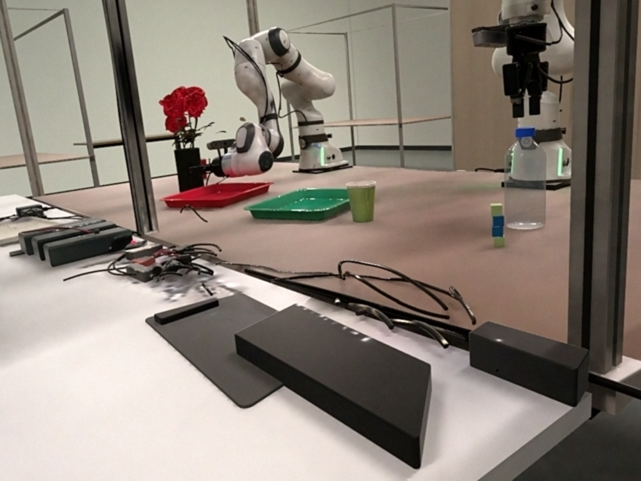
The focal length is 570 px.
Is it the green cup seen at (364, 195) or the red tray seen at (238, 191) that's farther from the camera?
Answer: the red tray
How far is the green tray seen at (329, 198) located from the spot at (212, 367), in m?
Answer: 1.09 meters
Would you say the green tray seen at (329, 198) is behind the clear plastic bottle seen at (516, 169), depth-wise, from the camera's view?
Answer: yes
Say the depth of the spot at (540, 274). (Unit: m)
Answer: 0.89 meters
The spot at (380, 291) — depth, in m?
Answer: 0.78 meters
